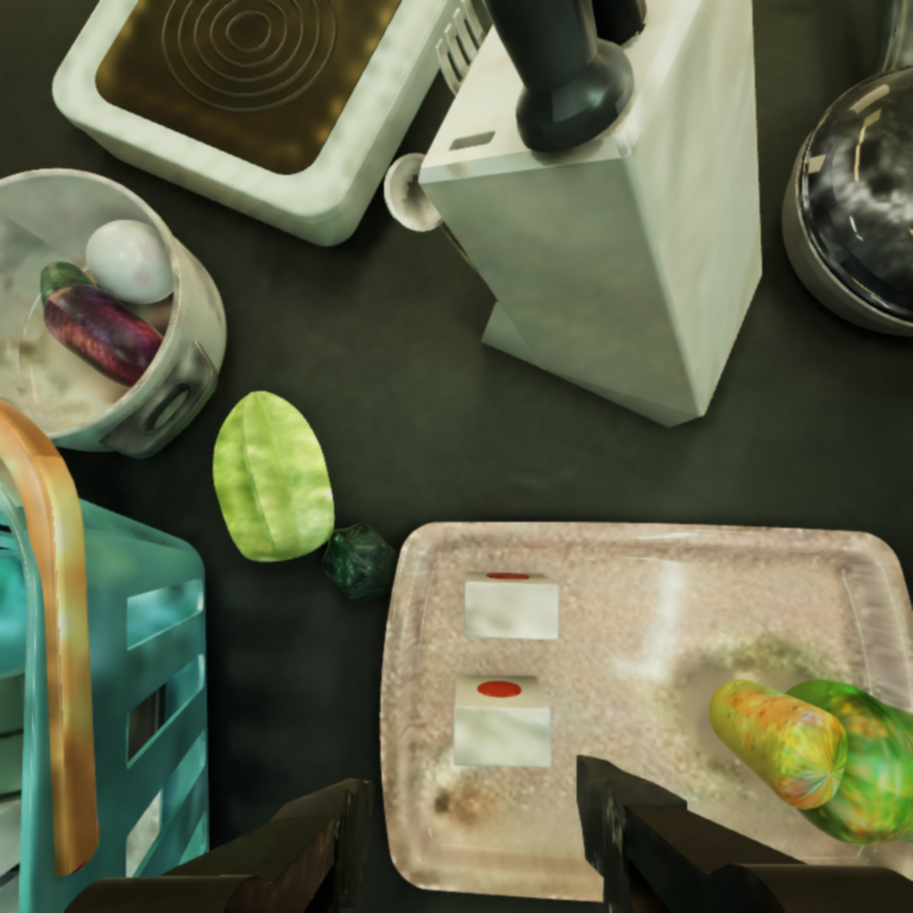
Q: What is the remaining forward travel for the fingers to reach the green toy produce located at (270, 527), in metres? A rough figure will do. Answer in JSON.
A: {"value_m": 0.06}
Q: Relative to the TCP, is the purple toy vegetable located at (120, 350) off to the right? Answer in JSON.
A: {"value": false}
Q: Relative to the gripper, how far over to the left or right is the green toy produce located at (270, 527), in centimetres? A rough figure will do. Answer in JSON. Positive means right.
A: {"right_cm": -8}
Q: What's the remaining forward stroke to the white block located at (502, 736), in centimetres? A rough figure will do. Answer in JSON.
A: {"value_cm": 6}
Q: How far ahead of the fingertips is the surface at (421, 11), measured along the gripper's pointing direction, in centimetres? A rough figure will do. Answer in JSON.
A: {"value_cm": 7}
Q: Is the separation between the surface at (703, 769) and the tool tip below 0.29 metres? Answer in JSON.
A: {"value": true}
